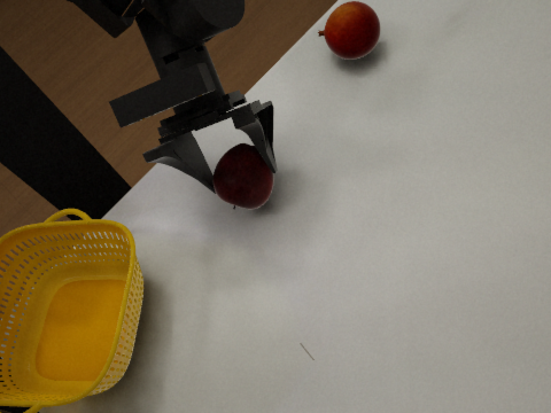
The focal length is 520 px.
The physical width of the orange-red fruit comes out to 2.7 inches.
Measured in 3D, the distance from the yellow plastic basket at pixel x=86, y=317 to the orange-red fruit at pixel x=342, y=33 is 18.2 inches.
